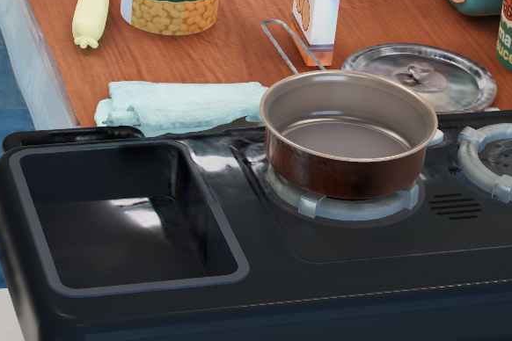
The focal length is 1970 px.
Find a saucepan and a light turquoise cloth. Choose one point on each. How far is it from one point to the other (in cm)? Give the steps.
Saucepan: pixel (338, 107), depth: about 112.0 cm
Light turquoise cloth: pixel (190, 101), depth: about 121.8 cm
Difference in the image plane: about 8.6 cm
Depth difference = 121.8 - 112.0 = 9.8 cm
Straight-line distance = sqrt(difference in the image plane^2 + depth difference^2) = sqrt(8.6^2 + 9.8^2) = 13.0 cm
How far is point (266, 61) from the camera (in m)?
1.292
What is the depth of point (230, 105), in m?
1.154
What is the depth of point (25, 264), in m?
0.995
